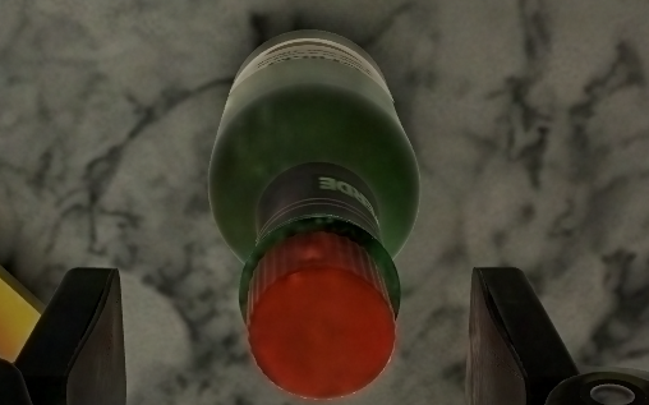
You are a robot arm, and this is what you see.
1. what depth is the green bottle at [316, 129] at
237 mm.
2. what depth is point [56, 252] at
357 mm.
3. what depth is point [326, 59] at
286 mm.
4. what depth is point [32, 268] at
359 mm.
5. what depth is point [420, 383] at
373 mm.
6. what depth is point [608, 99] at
347 mm.
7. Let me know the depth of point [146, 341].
367 mm.
